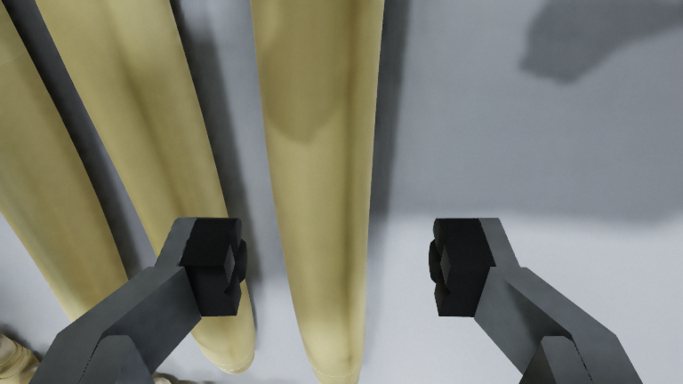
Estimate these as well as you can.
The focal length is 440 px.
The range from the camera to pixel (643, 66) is 4.5 in.
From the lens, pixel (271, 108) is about 4.5 in away.
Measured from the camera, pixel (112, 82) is 4.6 in away.
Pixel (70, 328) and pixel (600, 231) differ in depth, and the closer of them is pixel (70, 328).
